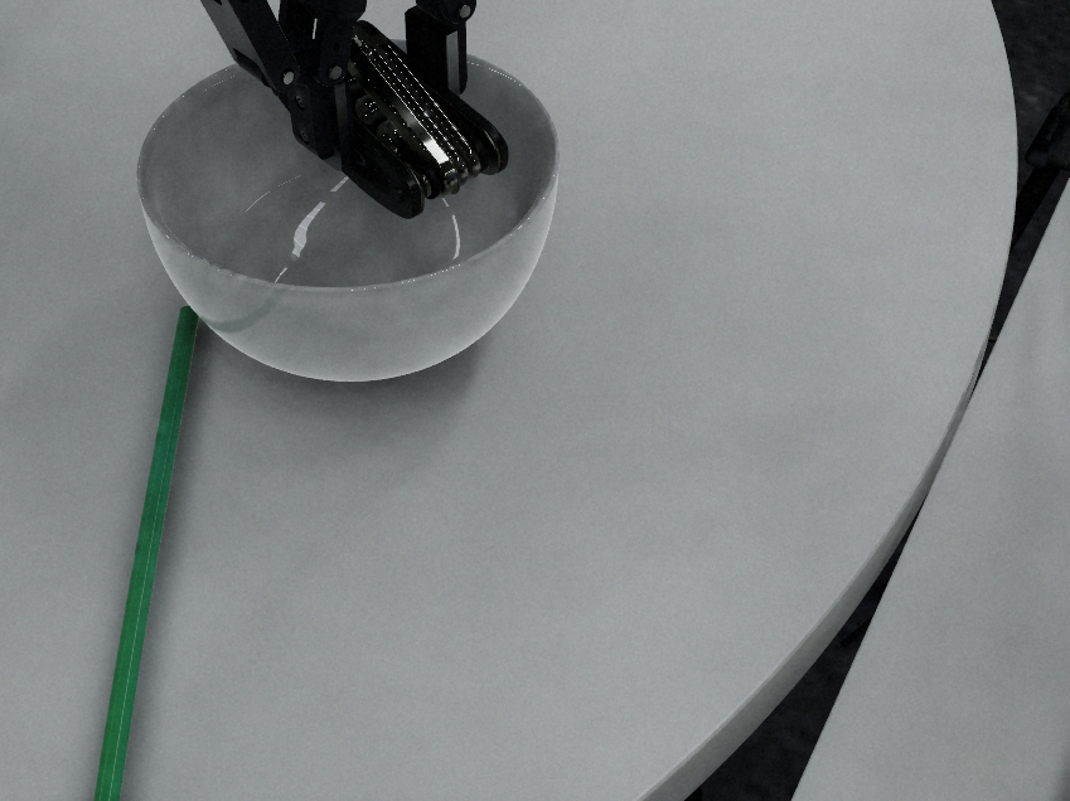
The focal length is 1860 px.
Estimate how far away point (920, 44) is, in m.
0.849
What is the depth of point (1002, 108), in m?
0.813
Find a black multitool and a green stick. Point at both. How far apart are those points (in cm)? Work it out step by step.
Black multitool: pixel (396, 122), depth ≈ 63.8 cm
Green stick: pixel (149, 542), depth ≈ 63.6 cm
Gap across the image ≈ 16.7 cm
Depth gap = 63.8 - 63.6 = 0.2 cm
Distance = sqrt(gap across the image^2 + depth gap^2) = sqrt(16.7^2 + 0.2^2) = 16.7 cm
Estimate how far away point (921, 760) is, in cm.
58.1
